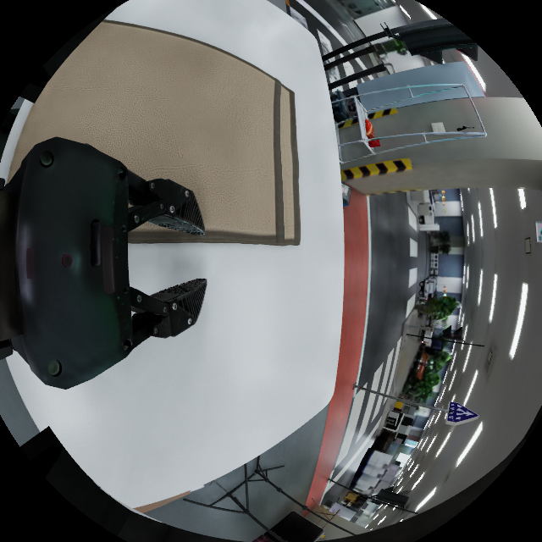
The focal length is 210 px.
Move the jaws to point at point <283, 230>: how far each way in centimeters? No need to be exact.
right 7; up 4
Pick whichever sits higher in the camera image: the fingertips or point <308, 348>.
the fingertips
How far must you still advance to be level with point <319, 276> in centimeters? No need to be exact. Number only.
21
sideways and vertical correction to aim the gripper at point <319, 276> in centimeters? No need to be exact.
right 13; down 4
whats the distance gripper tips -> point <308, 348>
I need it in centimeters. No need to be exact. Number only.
29
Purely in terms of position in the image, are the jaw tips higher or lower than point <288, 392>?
higher
